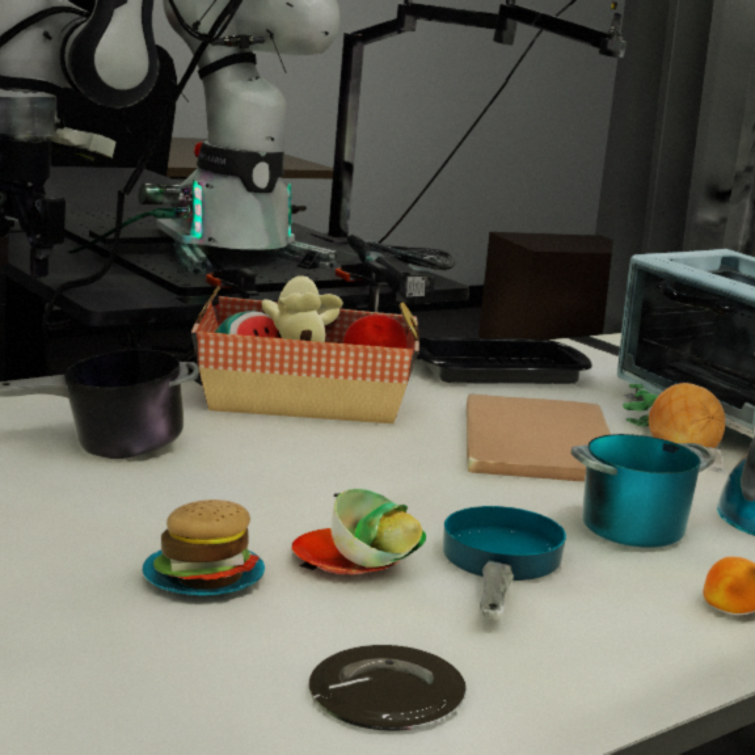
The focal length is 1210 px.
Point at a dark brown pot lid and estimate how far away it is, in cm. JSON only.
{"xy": [383, 684], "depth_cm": 86.5}
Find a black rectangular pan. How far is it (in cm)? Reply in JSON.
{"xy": [455, 361], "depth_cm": 176.3}
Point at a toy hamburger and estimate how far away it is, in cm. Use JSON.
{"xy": [197, 549], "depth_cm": 96.8}
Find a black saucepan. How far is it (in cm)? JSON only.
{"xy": [102, 392], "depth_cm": 121.4}
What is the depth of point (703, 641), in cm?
101.3
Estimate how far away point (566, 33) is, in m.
1.935
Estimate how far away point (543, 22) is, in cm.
195.3
